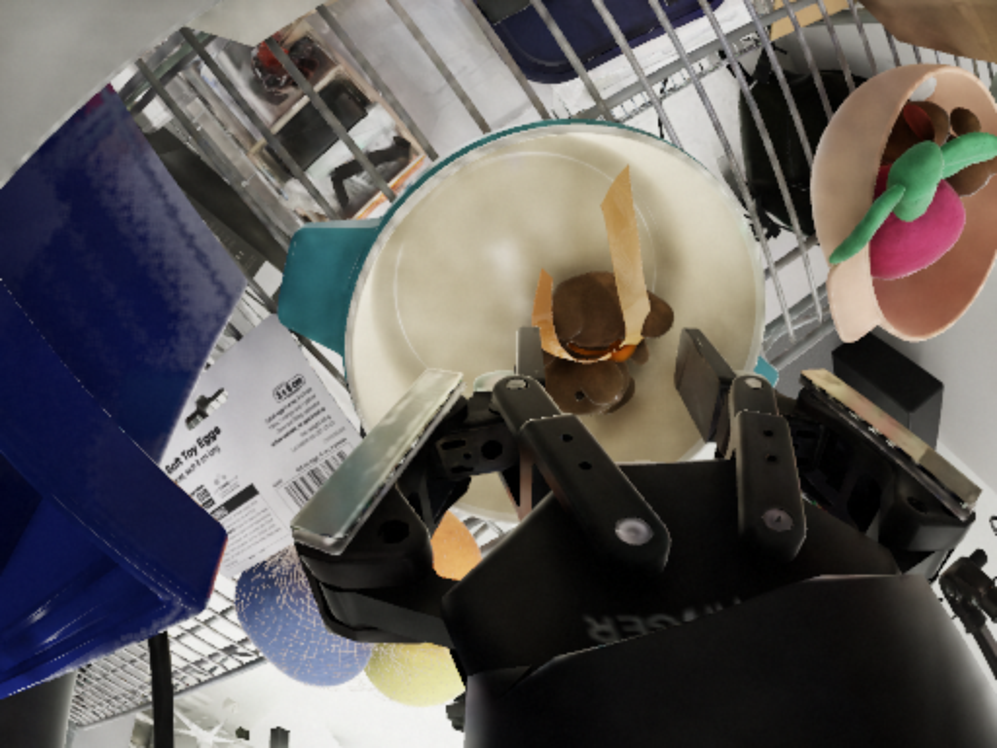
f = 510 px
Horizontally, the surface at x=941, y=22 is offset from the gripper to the right.
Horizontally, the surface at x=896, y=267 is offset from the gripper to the right.
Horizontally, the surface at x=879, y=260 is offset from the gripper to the right.
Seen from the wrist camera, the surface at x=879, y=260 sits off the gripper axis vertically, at 3.7 centimetres up.
